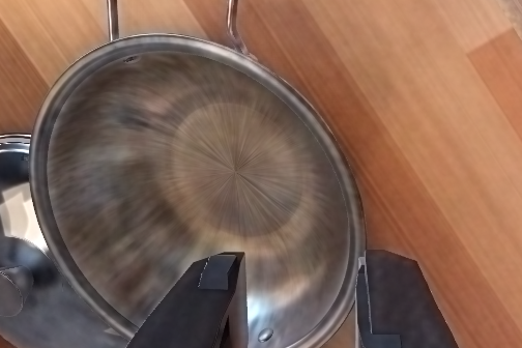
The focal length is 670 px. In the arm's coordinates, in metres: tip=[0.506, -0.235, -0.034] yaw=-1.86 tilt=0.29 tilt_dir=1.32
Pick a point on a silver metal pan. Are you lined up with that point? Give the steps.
Silver metal pan: at (257, 171)
Spot straight below the gripper: (351, 220)
Offset right in the picture ≈ -0.032 m
Offset up in the picture ≈ 0.004 m
Picture right, in the arm's axes = (cos(yaw), sin(yaw)) = (cos(-1.86), sin(-1.86)) = (-0.285, -0.958)
Picture up, in the arm's axes = (-sin(yaw), cos(yaw)) = (0.958, -0.285)
Move = offset right × picture right + offset up × picture up = -0.032 × (-0.285, -0.958) + 0.004 × (0.958, -0.285) = (0.013, 0.030) m
New position = tip + move = (0.506, -0.235) + (0.013, 0.030) = (0.519, -0.205) m
Distance to move = √(0.013² + 0.030²) = 0.033 m
Lined up (within 0.02 m)? 0.033 ≥ 0.02, so no
